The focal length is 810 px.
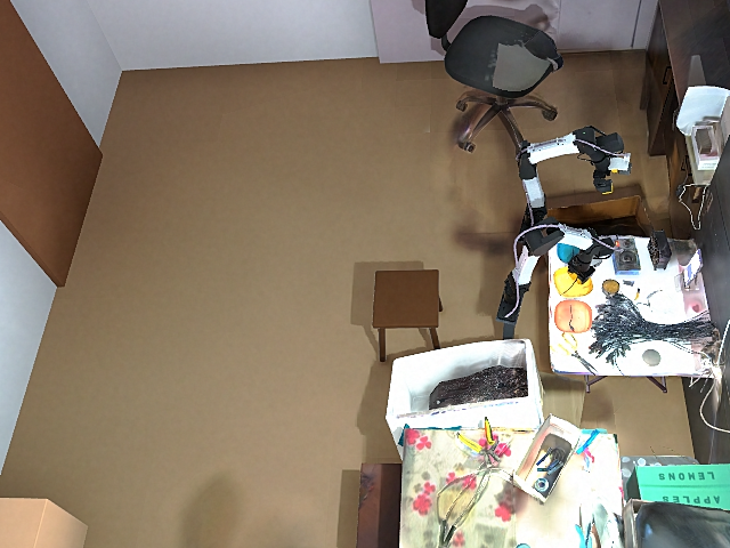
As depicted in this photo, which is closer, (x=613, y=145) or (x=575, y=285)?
(x=613, y=145)

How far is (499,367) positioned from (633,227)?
3.331 feet

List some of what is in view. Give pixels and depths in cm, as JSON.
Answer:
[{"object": "stool", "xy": [416, 292], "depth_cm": 349.2}, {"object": "yellow handled scissors", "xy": [574, 347], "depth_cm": 306.0}, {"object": "yellow tray", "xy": [564, 280], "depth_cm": 322.4}, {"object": "black cables", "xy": [479, 376], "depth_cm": 329.4}, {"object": "cooling fan", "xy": [659, 251], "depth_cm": 312.0}]

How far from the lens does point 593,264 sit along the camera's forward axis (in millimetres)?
3129

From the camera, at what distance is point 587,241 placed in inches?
115.80

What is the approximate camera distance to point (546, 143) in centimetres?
296.1

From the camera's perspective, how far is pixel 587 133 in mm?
2906

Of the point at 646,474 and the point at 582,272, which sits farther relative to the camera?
the point at 582,272

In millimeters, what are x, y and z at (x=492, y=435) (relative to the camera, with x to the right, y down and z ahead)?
(453, 575, 2895)

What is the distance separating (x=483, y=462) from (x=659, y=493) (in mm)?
609

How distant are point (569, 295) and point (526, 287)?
0.711 ft

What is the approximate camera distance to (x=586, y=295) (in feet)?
10.346

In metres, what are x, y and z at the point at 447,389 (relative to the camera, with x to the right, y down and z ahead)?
(0.338, 0.473, 3.318)

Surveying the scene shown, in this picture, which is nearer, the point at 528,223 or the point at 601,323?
the point at 601,323

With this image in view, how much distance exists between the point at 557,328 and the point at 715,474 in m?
0.740

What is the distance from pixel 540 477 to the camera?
2.776 m

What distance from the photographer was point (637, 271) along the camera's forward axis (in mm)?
3171

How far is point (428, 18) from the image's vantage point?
12.290ft
